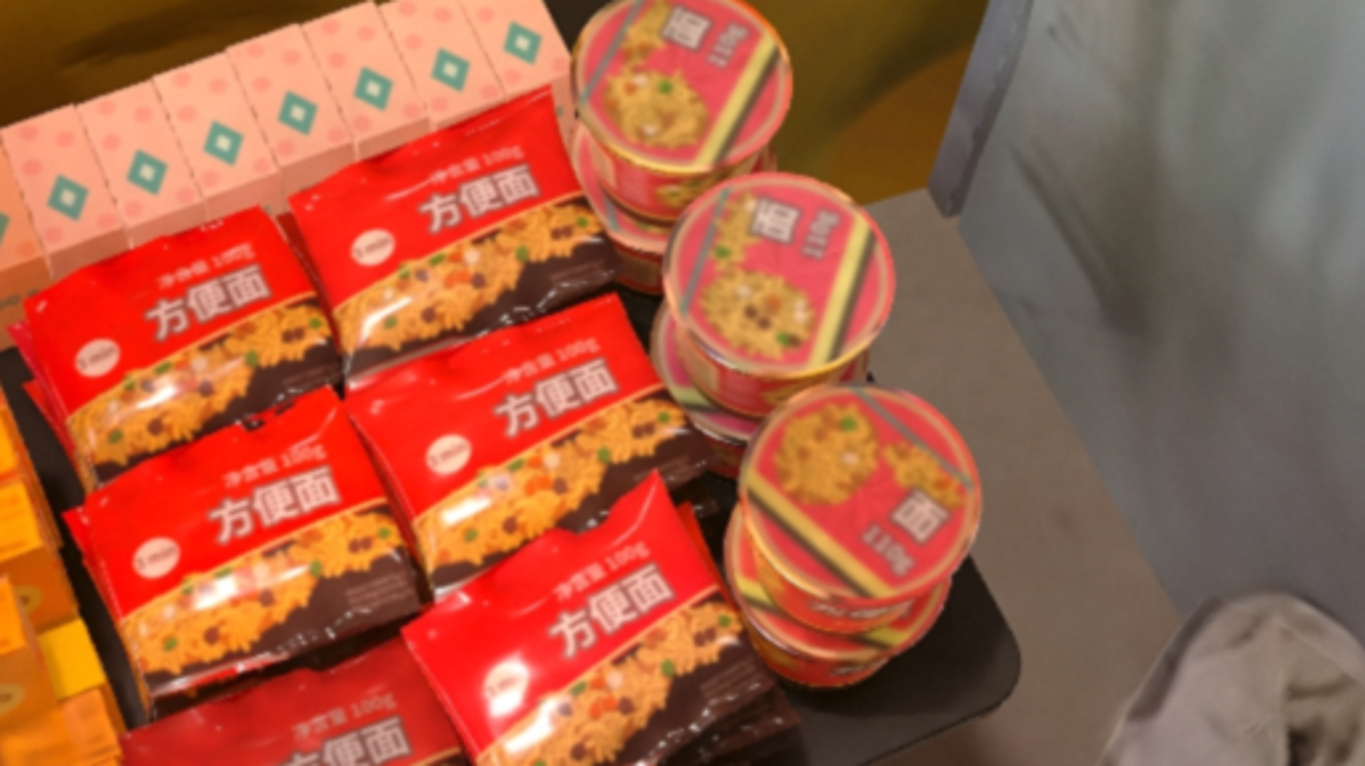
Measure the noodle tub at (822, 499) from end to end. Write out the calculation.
Actual span ≈ 14.4 cm
Edges: (831, 382), (891, 622)
Span in the image = √((891 - 831)² + (622 - 382)²) = 247 px
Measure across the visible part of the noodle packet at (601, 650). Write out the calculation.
Actual span ≈ 17.2 cm
Edges: (458, 732), (718, 585)
Span in the image = √((718 - 458)² + (732 - 585)²) = 299 px
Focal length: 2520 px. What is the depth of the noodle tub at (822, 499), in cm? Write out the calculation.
Depth = focal length × actual span / span in the image = 2520 × 14.4 / 247 = 146.9 cm
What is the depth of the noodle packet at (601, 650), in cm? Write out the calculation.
Depth = focal length × actual span / span in the image = 2520 × 17.2 / 299 = 145.0 cm
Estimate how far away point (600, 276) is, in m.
1.579
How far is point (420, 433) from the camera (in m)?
1.503
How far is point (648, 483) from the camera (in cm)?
150.3
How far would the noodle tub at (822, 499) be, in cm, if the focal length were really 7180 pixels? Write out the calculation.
Depth = focal length × actual span / span in the image = 7180 × 14.4 / 247 = 418.6 cm
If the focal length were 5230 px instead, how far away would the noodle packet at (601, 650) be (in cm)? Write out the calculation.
Depth = focal length × actual span / span in the image = 5230 × 17.2 / 299 = 300.9 cm
